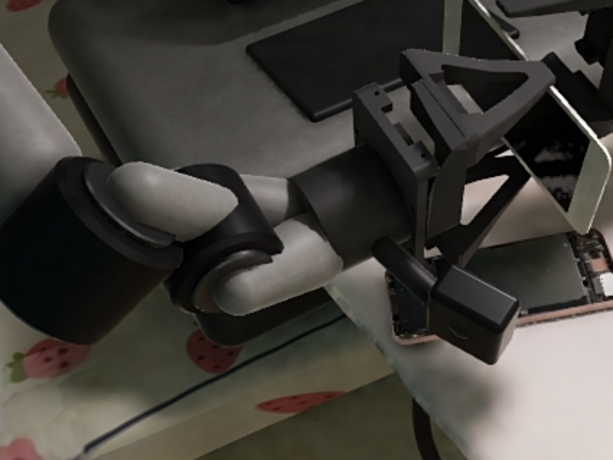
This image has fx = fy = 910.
Q: How far are the spot at column 126, row 231 and the opened phone housing at column 607, row 260 from each other?
A: 369 millimeters
Q: Compute the depth of the opened phone housing at column 607, row 260 in camera coordinates.
A: 622 millimeters
Q: checking depth order, the spot at column 414, row 193 or the spot at column 196, row 114 nearer the camera?
A: the spot at column 414, row 193
Q: What's the range from the camera to the spot at column 36, row 302?
A: 391 millimeters
Q: Estimate depth: the spot at column 126, row 231.
A: 387 millimeters
Q: Tell me the distance between the camera and the spot at column 131, row 19.
A: 956 millimeters
Q: Okay, the spot at column 193, row 172 versus the spot at column 95, row 51: which one's closer to the camera?
A: the spot at column 193, row 172
